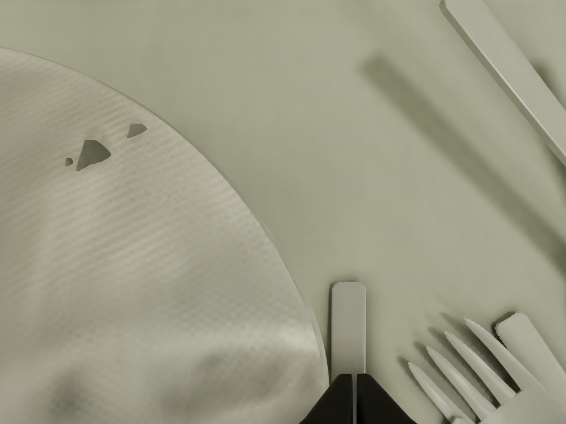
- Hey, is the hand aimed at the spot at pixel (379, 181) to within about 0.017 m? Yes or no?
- no
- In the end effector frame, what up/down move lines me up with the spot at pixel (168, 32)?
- up 0.083 m
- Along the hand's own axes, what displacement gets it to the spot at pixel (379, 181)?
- right 0.008 m / up 0.040 m / forward 0.047 m
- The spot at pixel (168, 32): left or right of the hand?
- left
